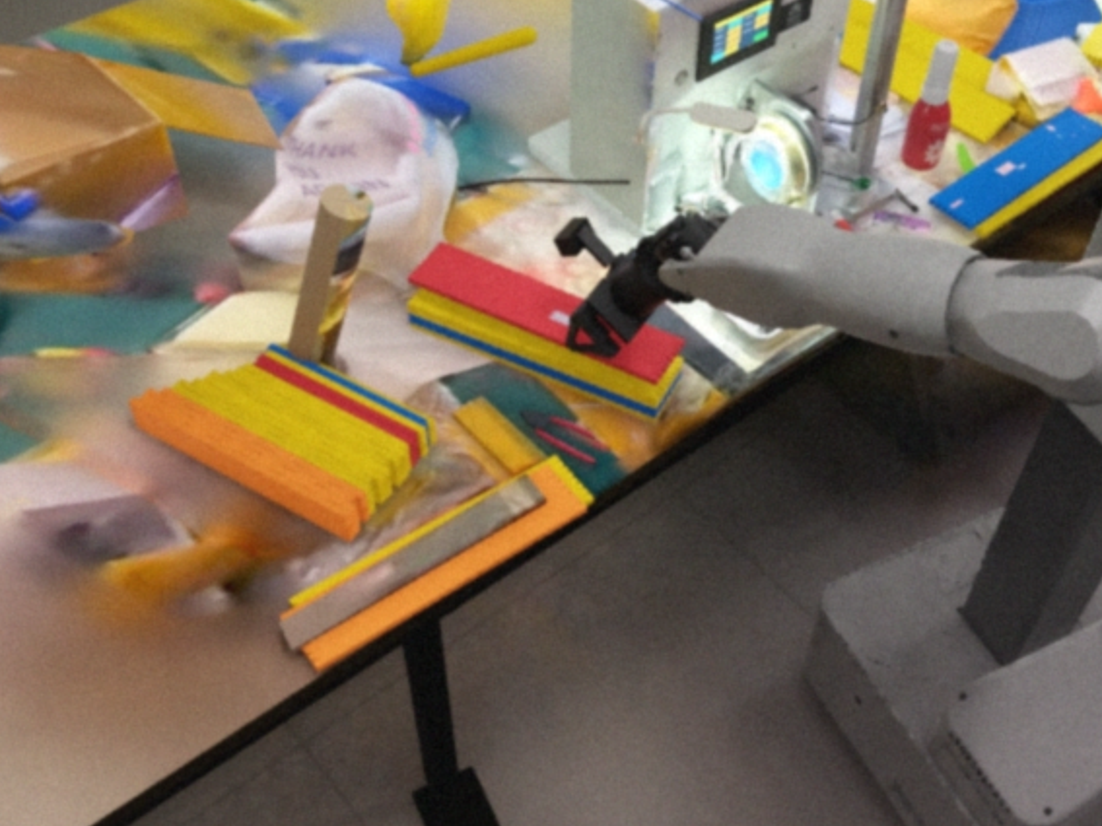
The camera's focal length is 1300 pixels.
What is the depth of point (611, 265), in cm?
149.7
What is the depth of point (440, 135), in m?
1.74
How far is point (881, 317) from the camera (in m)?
1.18
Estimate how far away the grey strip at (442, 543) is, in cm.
137.5
